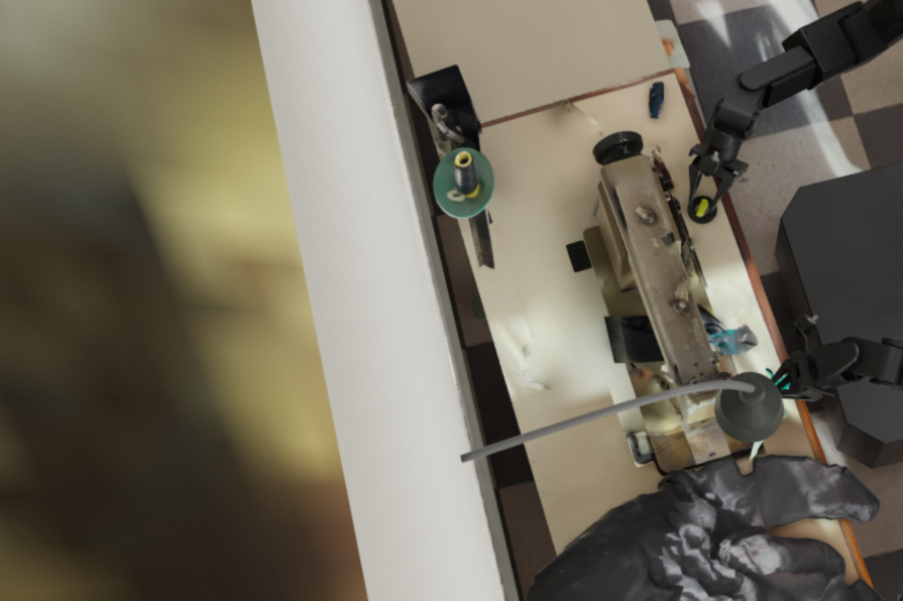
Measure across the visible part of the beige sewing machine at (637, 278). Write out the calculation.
Real size ≈ 17.9 cm
Opposite edges: (601, 290), (694, 260)
Size in the image = sqrt((694 - 601)^2 + (290 - 260)^2) = 98 px
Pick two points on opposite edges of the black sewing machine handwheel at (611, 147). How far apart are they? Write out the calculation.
Real size ≈ 8.8 cm
Opposite edges: (593, 154), (641, 138)
Size in the image = sqrt((641 - 593)^2 + (154 - 138)^2) = 51 px
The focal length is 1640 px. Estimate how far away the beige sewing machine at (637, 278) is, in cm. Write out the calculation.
Distance from the camera = focal length * real size / size in the image = 1640 * 17.9 / 98 = 299.6 cm
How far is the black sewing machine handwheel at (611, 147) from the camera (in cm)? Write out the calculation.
Distance from the camera = focal length * real size / size in the image = 1640 * 8.8 / 51 = 283.0 cm
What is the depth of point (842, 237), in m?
3.571
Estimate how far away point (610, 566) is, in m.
2.670
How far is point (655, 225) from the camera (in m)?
2.766
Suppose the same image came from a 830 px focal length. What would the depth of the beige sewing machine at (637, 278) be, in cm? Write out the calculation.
Distance from the camera = focal length * real size / size in the image = 830 * 17.9 / 98 = 151.6 cm
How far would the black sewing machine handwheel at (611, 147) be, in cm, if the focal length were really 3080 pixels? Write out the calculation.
Distance from the camera = focal length * real size / size in the image = 3080 * 8.8 / 51 = 531.5 cm
